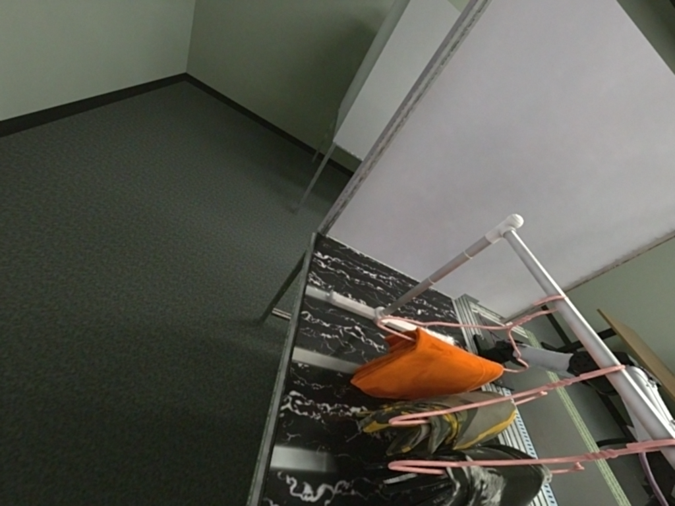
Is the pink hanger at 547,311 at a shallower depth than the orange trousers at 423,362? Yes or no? yes
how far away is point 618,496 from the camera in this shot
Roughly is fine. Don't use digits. eighty-nine centimetres
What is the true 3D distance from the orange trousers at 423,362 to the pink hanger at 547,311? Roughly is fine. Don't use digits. twenty-three centimetres
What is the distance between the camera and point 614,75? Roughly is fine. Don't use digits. sixty-two centimetres
